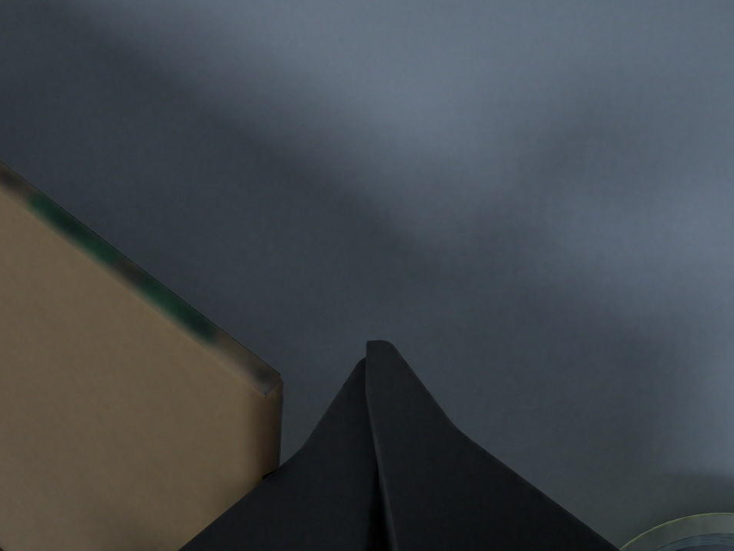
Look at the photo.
Seen from the camera, point (251,272) lies at a depth of 38 cm.
The depth of point (113,151) is 41 cm.
The depth of point (164,515) is 11 cm.
Point (730,17) is at a depth of 37 cm.
Point (535,438) lies at roughly 34 cm from the camera.
Point (590,285) lies at roughly 35 cm from the camera.
Point (306,193) sits 39 cm from the camera.
